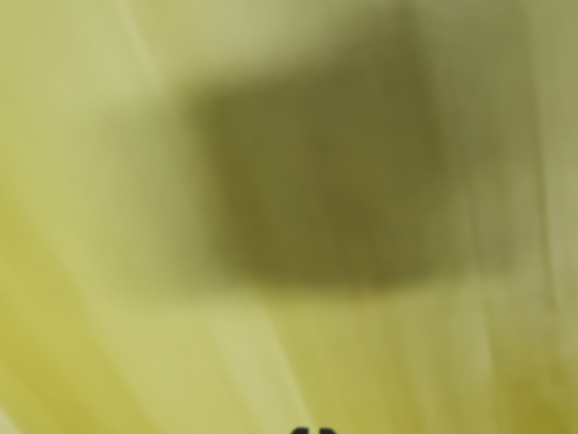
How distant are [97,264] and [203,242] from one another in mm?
42

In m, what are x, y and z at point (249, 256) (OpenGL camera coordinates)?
(-0.014, -0.015, -0.186)

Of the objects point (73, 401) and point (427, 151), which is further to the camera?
point (73, 401)

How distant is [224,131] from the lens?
167 mm

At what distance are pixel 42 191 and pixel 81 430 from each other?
0.121 meters

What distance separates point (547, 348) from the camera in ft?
0.635

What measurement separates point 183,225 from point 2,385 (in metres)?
0.121

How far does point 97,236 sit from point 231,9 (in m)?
0.091

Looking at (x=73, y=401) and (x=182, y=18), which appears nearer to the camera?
(x=182, y=18)

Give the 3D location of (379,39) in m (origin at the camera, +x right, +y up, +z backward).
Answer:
(0.026, 0.050, -0.152)

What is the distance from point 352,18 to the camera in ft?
0.494

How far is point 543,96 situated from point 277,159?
8.4cm

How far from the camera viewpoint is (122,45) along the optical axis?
0.159m

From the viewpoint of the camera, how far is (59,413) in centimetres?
22.9

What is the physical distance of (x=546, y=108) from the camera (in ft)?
0.512

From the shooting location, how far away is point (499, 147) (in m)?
0.162

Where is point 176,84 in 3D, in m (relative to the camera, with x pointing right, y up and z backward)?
(-0.034, 0.039, -0.162)

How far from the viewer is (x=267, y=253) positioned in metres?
0.185

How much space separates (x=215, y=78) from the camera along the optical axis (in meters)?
0.161

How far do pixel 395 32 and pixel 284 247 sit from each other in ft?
0.257
